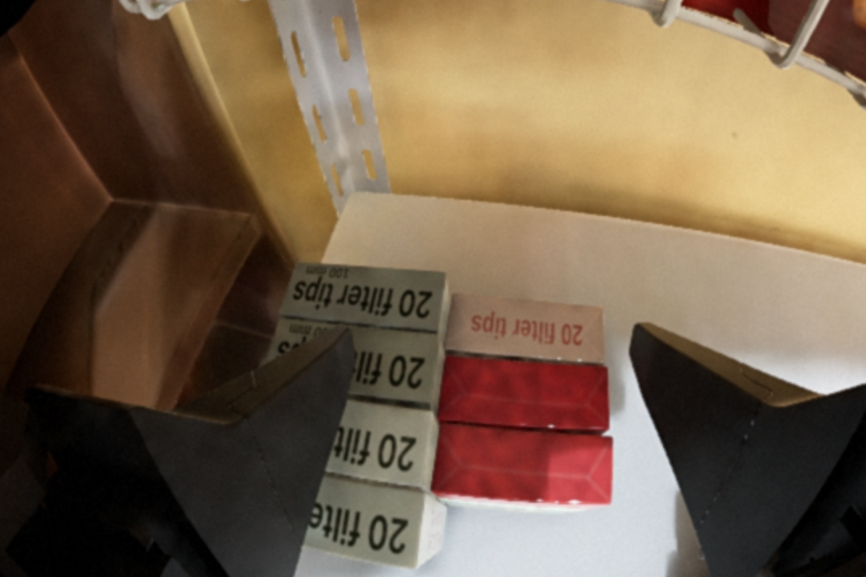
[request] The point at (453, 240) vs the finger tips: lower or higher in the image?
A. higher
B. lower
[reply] A
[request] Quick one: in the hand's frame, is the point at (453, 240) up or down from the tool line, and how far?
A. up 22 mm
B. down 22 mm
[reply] B
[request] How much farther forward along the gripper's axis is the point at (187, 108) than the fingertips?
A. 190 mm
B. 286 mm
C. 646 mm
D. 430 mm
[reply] A
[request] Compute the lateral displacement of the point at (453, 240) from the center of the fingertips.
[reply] Left 14 mm.
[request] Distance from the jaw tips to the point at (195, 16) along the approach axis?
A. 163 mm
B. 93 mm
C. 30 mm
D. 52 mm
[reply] A
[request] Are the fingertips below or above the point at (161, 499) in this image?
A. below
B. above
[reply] B
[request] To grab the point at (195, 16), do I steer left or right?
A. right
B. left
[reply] B
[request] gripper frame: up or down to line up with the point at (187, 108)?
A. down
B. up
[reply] B
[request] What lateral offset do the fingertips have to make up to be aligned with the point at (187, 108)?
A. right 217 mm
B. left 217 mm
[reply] B
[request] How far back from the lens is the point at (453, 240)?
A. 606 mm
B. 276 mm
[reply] B
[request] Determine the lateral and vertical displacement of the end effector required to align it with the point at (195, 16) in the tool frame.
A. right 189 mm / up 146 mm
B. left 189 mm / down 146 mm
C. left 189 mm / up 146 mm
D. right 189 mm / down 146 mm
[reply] C
